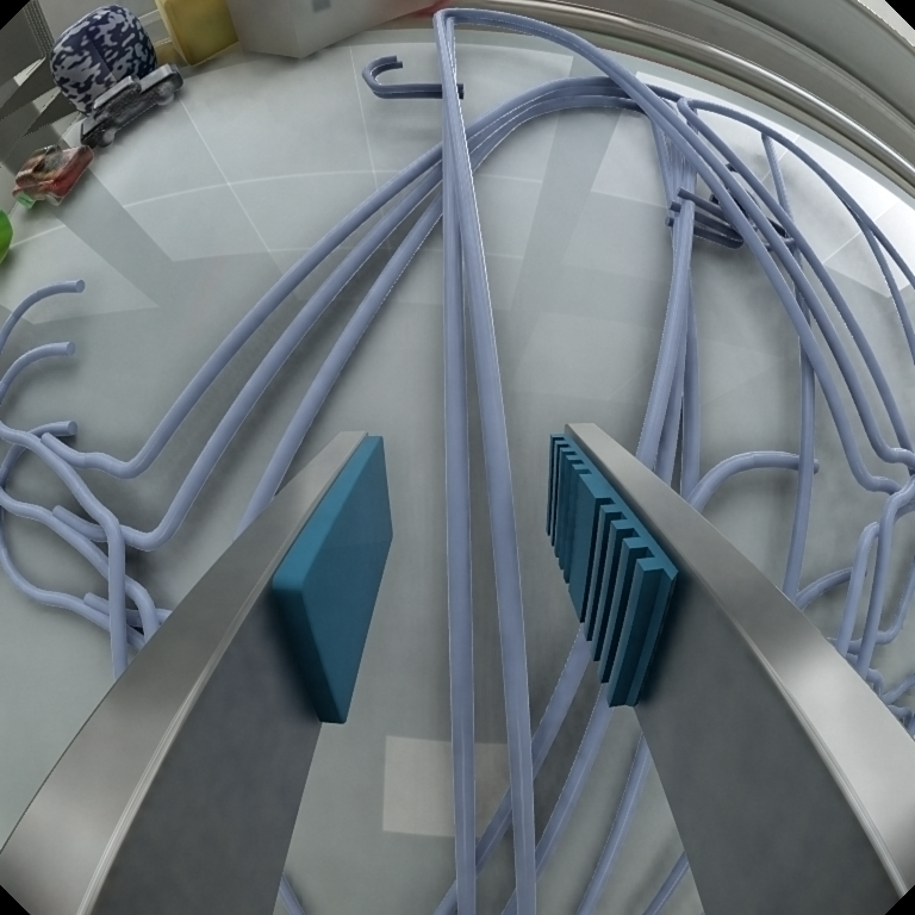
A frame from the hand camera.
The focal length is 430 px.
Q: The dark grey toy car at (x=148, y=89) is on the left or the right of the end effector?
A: Left.
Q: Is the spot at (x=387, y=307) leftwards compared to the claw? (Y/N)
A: Y.
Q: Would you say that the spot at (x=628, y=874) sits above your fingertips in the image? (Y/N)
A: N.
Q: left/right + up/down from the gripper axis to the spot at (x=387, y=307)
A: 2.1 cm left, 3.4 cm up.
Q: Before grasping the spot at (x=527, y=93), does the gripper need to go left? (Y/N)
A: N.
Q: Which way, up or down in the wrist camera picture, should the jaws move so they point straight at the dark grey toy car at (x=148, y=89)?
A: Up.
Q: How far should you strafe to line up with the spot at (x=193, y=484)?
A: 6.9 cm left.
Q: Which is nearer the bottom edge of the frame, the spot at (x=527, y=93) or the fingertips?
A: The fingertips.
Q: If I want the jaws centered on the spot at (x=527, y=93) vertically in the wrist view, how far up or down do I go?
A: 11.8 cm up.
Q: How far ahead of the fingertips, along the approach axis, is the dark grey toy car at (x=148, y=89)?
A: 9.8 cm.
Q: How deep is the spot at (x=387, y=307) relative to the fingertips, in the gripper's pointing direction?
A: 4.3 cm.
